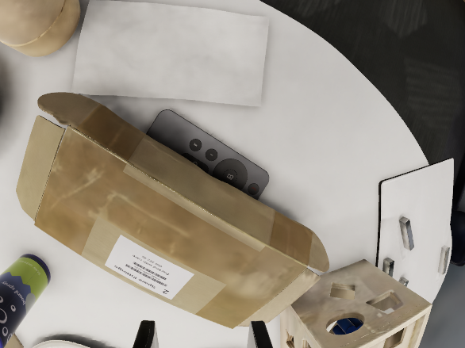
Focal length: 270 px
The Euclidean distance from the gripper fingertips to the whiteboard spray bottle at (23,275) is 235 mm.
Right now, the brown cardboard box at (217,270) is 121 mm from the gripper tips.
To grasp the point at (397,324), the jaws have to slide right.
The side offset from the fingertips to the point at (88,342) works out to 164 mm left.
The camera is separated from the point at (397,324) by 189 mm.
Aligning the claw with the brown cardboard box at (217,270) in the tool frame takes 11 mm right and 30 mm down.
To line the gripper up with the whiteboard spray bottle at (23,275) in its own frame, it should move 198 mm left and 58 mm down.
